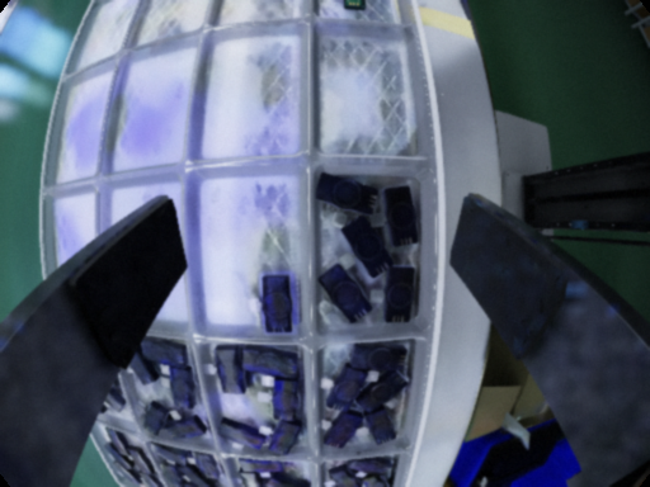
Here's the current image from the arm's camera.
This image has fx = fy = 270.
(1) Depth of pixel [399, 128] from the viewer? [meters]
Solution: Roughly 0.151 m
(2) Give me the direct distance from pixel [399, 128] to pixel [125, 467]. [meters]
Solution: Roughly 0.374 m
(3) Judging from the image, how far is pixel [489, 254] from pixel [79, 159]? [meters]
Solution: Roughly 0.250 m
